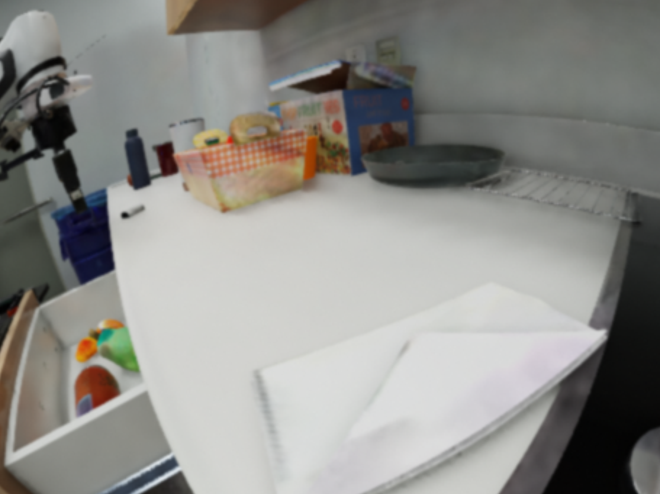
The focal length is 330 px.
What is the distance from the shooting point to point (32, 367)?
30.9 centimetres

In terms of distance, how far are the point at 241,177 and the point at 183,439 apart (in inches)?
15.73

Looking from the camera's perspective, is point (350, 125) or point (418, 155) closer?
point (350, 125)

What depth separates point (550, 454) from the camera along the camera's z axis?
3.21 inches

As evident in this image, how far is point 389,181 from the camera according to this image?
47.3 centimetres

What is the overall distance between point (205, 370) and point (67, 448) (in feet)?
0.67

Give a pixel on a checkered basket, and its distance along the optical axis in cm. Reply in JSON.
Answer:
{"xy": [253, 164], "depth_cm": 47.4}

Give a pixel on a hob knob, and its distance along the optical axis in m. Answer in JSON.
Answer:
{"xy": [659, 458], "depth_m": 0.054}

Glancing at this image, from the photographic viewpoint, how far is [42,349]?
1.232 ft

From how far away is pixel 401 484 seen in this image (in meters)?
0.09

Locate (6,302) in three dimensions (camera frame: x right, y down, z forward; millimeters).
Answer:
(-845, 124, 566)

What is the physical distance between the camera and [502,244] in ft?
0.84

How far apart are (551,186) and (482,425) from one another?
439 millimetres

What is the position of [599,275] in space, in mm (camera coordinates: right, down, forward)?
(193, 20, 182)

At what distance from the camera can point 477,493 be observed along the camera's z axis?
3.25 inches

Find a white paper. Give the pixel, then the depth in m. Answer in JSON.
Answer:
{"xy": [453, 367], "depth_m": 0.126}

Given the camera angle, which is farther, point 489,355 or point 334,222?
point 334,222

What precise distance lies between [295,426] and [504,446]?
0.08 m

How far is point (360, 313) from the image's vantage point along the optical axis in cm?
19.8

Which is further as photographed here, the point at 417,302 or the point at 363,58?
the point at 363,58

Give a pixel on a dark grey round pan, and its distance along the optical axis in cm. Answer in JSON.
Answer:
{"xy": [485, 162], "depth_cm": 41.5}
